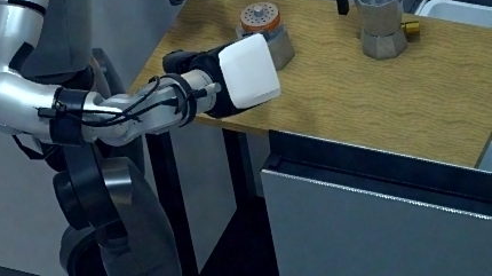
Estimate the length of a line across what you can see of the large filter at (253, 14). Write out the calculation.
Physical size: about 5.1 cm
Edges: (240, 14), (278, 14)
Size in the image = 278 - 240 = 38 px
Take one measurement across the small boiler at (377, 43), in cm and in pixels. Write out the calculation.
Physical size: about 5.8 cm
Edges: (361, 45), (406, 40)
Size in the image = sqrt((406 - 361)^2 + (45 - 40)^2) = 45 px
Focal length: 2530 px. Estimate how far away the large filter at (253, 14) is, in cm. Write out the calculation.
Distance from the camera = focal length * physical size / size in the image = 2530 * 5.1 / 38 = 339.6 cm
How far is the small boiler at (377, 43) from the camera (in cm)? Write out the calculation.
Distance from the camera = focal length * physical size / size in the image = 2530 * 5.8 / 45 = 326.1 cm
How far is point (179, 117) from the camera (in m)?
2.983
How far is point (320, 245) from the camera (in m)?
3.227
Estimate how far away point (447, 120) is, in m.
3.208
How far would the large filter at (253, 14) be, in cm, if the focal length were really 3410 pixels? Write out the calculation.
Distance from the camera = focal length * physical size / size in the image = 3410 * 5.1 / 38 = 457.7 cm
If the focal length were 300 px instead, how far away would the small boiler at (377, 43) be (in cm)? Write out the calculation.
Distance from the camera = focal length * physical size / size in the image = 300 * 5.8 / 45 = 38.7 cm
